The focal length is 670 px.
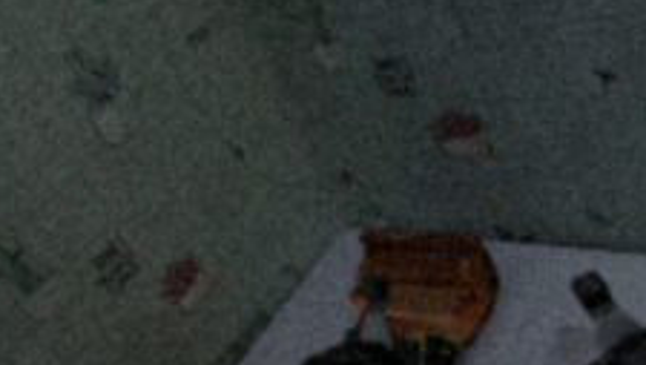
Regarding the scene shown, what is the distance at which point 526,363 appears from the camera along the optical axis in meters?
0.755

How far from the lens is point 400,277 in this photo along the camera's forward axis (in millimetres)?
963

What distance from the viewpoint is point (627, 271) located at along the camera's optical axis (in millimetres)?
793

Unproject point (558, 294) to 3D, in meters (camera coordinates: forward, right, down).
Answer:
(0.819, 0.294, 0.142)

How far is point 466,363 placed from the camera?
2.631 ft

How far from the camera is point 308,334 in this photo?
1.011 metres

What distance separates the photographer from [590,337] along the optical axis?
0.737 metres

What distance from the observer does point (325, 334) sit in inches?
38.96

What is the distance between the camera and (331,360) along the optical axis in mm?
691

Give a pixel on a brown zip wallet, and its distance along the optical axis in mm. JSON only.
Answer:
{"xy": [432, 283], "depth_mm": 932}

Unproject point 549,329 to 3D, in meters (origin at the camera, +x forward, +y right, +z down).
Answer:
(0.780, 0.272, 0.177)
